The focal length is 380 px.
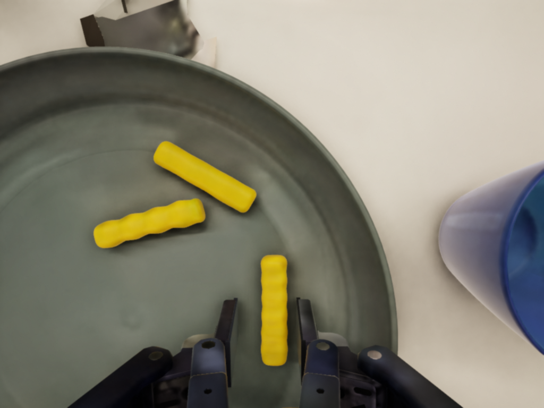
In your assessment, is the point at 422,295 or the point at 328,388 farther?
the point at 422,295

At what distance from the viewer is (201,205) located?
18.5 centimetres

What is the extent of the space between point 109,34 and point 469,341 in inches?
9.70

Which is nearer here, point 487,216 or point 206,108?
point 487,216

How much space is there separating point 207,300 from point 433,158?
0.14 metres

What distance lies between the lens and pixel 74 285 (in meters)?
0.19

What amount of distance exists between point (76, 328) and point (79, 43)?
0.482 ft

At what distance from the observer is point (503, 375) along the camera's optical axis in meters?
0.20

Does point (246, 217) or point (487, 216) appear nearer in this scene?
point (487, 216)

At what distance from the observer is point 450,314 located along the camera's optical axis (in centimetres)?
19.9

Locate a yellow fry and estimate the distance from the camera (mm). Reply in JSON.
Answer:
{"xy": [274, 277], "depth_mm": 180}

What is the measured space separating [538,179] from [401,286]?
3.80 inches

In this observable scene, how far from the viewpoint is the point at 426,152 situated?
198mm

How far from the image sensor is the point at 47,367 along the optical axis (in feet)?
0.63

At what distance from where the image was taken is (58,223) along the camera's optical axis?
19.3 cm

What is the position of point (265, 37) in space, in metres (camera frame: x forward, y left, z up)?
(0.197, 0.003, 0.086)

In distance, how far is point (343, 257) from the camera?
0.602ft

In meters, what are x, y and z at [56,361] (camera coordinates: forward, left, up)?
(0.193, 0.110, -0.080)
